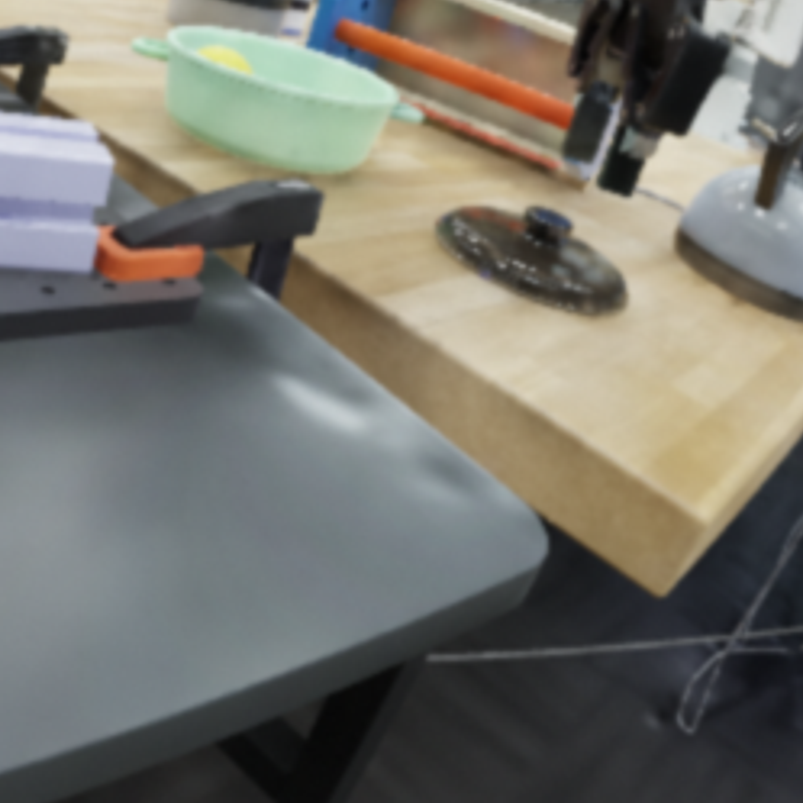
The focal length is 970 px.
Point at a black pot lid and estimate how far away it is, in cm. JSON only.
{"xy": [546, 253], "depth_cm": 52.6}
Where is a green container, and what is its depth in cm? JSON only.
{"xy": [324, 101], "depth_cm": 54.7}
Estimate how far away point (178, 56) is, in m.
0.570
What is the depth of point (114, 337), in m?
0.336
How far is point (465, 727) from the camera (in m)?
1.223
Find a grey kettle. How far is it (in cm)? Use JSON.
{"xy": [765, 243], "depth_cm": 60.9}
